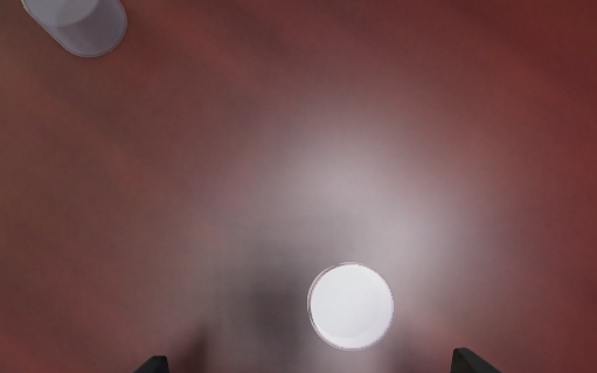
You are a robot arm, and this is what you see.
Nearer to camera: the cylinder at pixel column 352, row 297, or pixel column 46, row 111? Answer: the cylinder at pixel column 352, row 297
Work out how far pixel column 443, row 260 is from the camera's viewpoint. (in m) No need to be exact. Answer: 0.18 m
how far away is pixel column 200, row 110 from the camera in this shot
(in m) No need to be exact. Answer: 0.19 m
How much distance separates the camera from pixel column 334, row 249 in m? No need to be exact. Answer: 0.18 m
